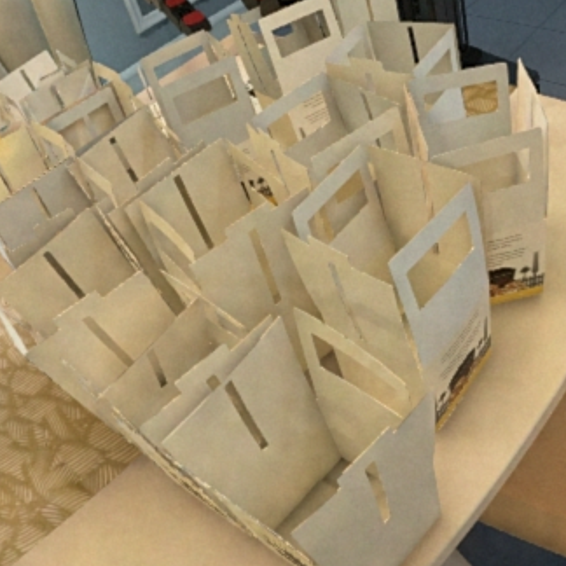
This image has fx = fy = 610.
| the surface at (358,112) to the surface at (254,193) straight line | 12.5 centimeters |
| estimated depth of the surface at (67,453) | 58.2 centimeters |
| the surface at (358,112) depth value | 55.1 centimeters |
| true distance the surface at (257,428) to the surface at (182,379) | 9.3 centimeters |
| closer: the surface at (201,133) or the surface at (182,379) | The surface at (182,379) |
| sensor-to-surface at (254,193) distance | 53.7 centimeters |
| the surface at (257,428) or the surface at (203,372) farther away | The surface at (257,428) |
